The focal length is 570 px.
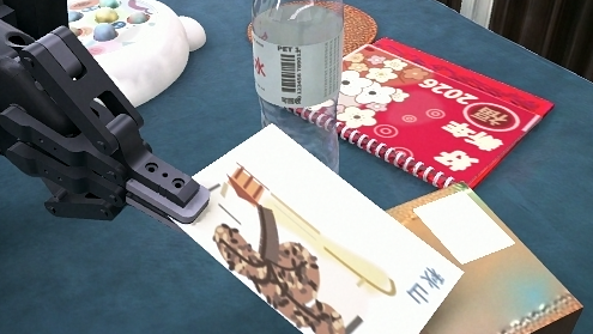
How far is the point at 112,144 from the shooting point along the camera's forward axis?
0.273m

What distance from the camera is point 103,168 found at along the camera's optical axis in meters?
0.288

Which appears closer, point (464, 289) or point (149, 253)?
point (464, 289)

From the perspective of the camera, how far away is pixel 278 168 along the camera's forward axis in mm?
328

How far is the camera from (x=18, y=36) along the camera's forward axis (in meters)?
0.309

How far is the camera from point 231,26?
0.720 meters

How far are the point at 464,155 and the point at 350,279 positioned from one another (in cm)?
25.0

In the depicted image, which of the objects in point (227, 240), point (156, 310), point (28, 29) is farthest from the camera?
point (156, 310)

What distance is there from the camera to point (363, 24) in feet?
2.303

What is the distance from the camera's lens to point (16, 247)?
1.467 feet

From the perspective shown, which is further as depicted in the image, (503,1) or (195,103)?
(503,1)

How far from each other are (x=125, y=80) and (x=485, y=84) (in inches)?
14.27

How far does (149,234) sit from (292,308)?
0.216 m

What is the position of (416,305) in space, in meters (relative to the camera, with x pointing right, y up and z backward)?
(0.060, -0.069, -0.283)

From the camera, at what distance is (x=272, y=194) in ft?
1.031

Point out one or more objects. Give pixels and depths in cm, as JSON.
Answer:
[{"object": "white picture card", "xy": [351, 307], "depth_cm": 27.5}, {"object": "red spiral calendar", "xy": [441, 117], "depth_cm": 53.9}]

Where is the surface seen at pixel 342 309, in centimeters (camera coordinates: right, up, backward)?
(2.2, -6.8, -27.3)

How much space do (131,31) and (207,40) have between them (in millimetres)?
109
